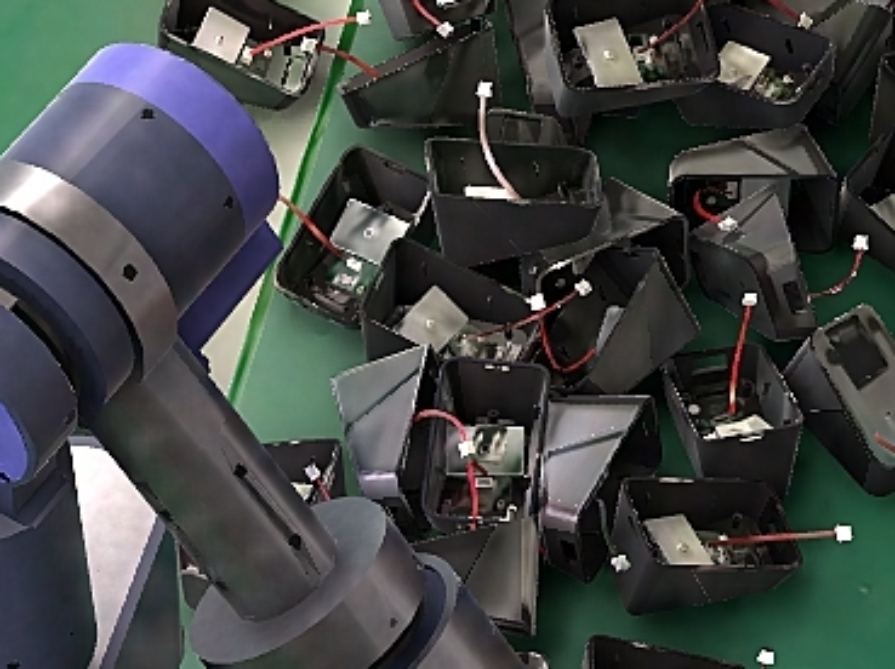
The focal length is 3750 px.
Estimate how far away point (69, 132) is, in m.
0.914
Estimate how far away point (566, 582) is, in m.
1.370
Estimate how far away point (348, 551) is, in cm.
95.9
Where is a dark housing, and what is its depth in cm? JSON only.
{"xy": [568, 502], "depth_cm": 134.3}
